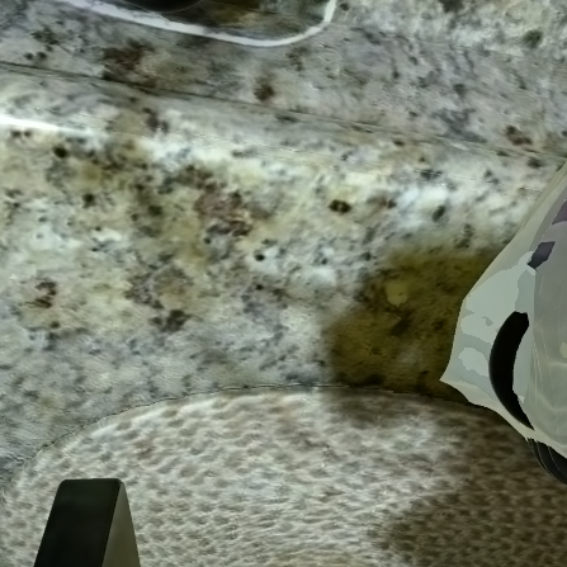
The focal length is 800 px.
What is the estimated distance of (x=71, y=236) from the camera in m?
0.295

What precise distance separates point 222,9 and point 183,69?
0.168 ft

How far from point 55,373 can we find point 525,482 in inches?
9.14

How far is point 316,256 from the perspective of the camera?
0.297 meters

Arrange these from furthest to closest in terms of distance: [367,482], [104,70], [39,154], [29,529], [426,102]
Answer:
[29,529], [367,482], [426,102], [104,70], [39,154]

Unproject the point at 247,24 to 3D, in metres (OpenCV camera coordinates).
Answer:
(-0.015, -0.109, 0.341)

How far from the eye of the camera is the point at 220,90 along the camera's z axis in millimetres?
305

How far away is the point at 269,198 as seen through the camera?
27.7 cm

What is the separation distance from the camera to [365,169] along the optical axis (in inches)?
10.79

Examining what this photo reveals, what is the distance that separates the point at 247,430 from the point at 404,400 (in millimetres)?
75

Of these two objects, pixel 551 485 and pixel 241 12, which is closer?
pixel 241 12

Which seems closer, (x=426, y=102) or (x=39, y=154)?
(x=39, y=154)

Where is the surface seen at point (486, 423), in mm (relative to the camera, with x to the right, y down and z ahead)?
(92, 63, 360)

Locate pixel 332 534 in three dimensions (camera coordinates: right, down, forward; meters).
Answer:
(0.028, 0.140, 0.444)

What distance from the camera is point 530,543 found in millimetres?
442

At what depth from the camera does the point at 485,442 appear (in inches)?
14.60

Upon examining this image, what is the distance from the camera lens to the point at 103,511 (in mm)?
91

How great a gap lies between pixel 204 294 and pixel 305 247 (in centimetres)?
4.7

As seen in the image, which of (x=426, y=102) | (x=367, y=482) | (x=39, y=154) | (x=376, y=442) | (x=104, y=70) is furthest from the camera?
(x=367, y=482)

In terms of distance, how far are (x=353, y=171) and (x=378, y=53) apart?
0.304 feet

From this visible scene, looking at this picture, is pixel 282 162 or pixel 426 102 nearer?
pixel 282 162

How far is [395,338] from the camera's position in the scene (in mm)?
328
